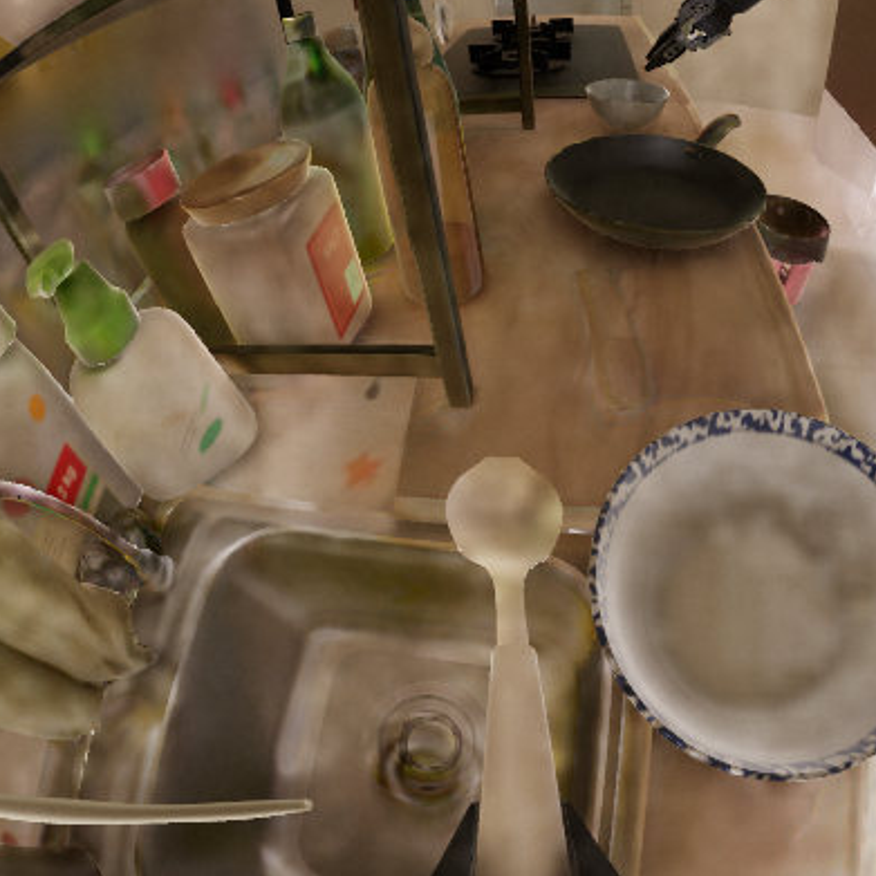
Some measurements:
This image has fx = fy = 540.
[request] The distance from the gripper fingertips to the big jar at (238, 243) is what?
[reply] about 13.0 inches
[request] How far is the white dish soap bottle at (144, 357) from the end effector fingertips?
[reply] about 11.6 inches
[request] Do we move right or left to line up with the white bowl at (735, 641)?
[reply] right
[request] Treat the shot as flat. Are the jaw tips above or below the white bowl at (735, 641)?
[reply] below
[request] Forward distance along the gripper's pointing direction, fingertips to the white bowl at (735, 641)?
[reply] about 6.2 inches
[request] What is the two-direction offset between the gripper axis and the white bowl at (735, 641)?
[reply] 4.5 inches right and 2.2 inches down
